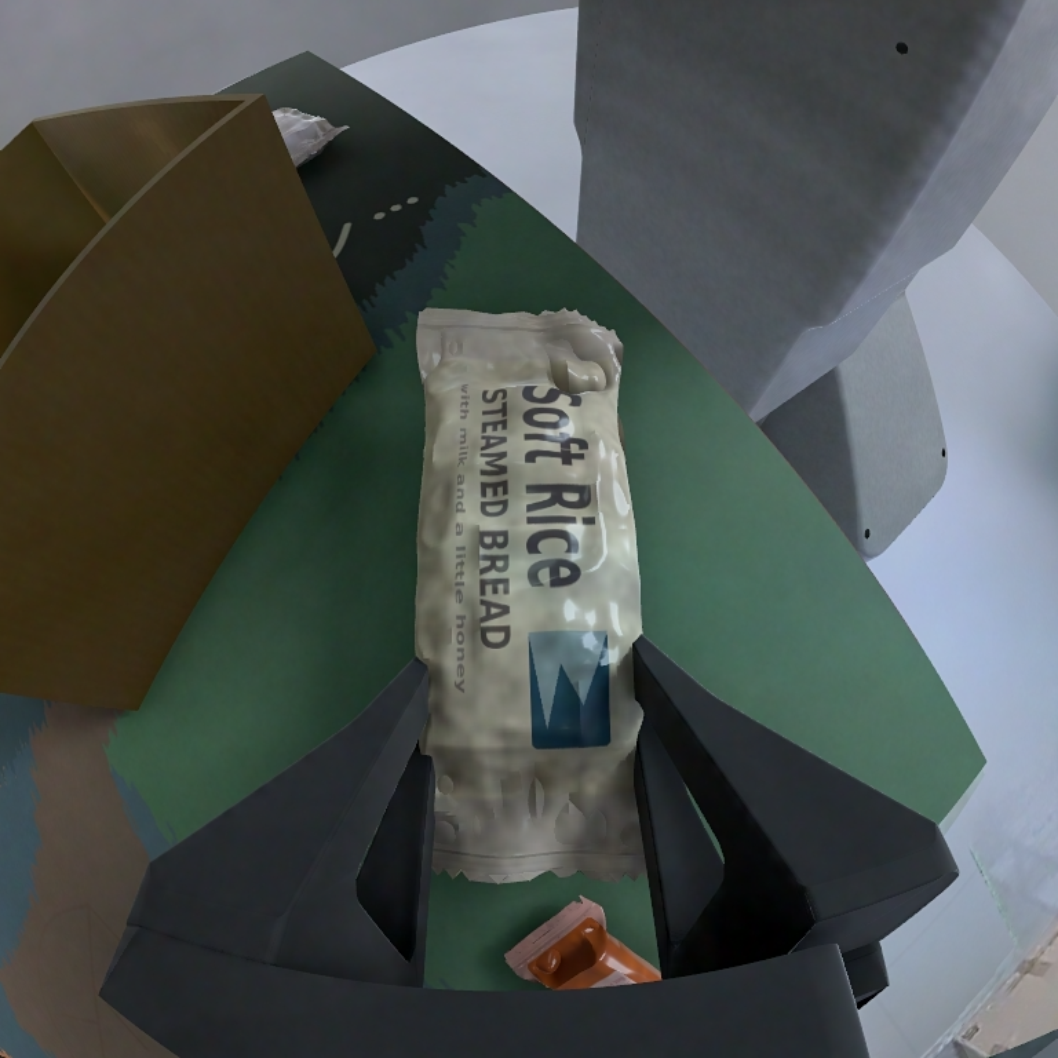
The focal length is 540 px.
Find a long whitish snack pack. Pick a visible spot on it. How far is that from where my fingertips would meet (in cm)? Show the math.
Where the fingertips would meet: at (530, 663), depth ~ 11.3 cm
Long whitish snack pack: at (540, 584), depth ~ 9.9 cm
Ahead = object depth - fingertip depth = 9.9 - 11.3 = -1.4 cm
Right of the fingertips ~ 0.2 cm
Down from the fingertips ~ -1.8 cm
Total distance = sqrt(ahead**2 + right**2 + down**2) = sqrt((-1.4)**2 + 0.2**2 + (-1.8)**2) = 2.3 cm
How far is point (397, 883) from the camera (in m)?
0.081
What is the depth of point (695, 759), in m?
0.064
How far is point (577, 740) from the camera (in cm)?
9.4
